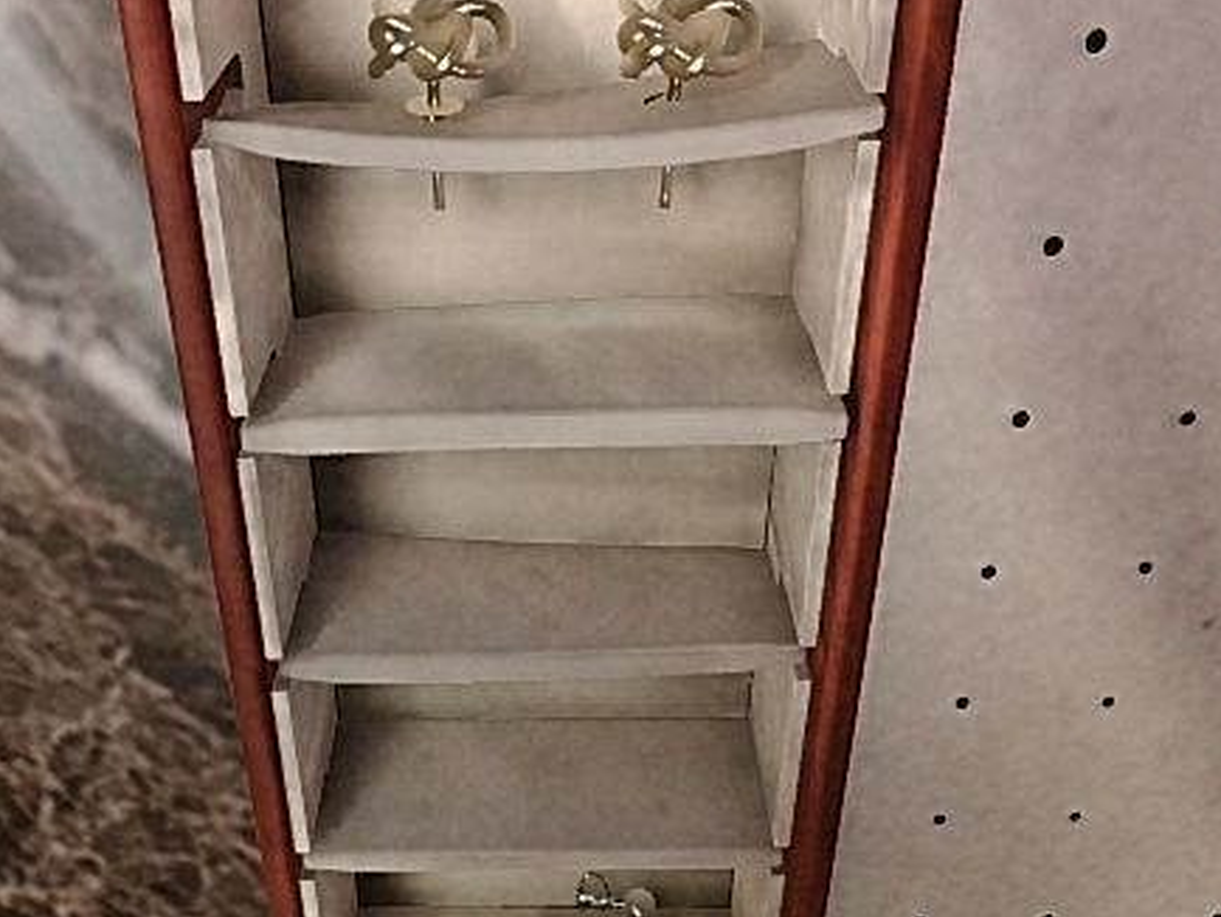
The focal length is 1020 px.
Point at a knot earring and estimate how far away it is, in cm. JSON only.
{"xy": [448, 49], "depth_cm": 8.0}
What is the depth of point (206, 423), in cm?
8.9
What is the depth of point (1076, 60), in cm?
7.7
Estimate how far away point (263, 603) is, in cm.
9.8
